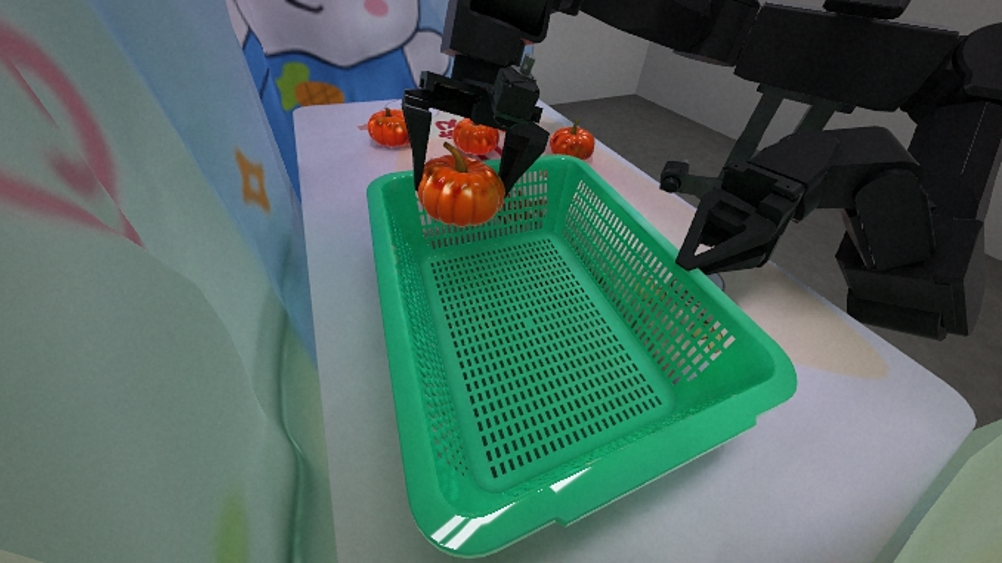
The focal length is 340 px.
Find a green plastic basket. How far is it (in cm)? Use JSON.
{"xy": [727, 413], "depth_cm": 21.0}
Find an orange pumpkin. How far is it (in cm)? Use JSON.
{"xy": [470, 188], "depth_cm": 30.3}
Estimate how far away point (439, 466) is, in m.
0.185
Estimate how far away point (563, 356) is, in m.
0.345
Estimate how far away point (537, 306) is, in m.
0.389
